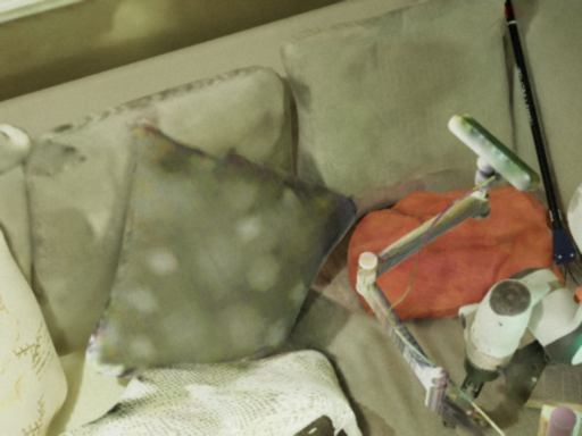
The 3D distance between the dark spotted pillow @ (208, 231) and the long black pole @ (559, 256) comes to 74 cm.
The estimated depth of pixel (335, 30) from the camera is 277 cm.
Along the camera's viewing axis, the long black pole @ (559, 256) is 291 cm out.
